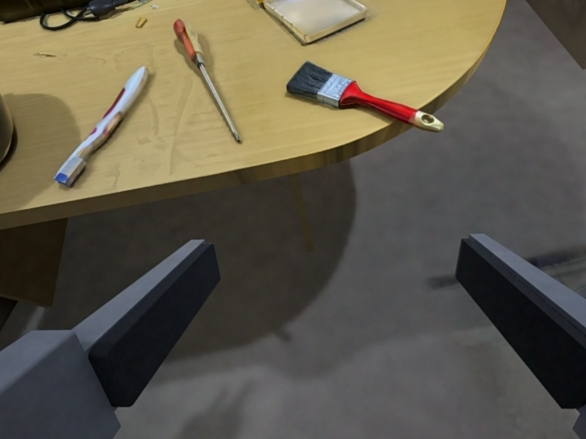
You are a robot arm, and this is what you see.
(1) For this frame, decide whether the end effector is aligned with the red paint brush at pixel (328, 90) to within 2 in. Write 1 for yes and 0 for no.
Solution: 0
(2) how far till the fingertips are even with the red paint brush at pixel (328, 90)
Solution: About 12.0 in
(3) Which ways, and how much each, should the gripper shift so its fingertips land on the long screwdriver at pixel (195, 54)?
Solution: Left by 6.9 in, up by 4.5 in and forward by 14.2 in
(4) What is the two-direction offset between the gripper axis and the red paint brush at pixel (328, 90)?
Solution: Left by 0.2 in and up by 2.8 in
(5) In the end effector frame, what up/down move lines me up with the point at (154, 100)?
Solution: Up by 2.4 in
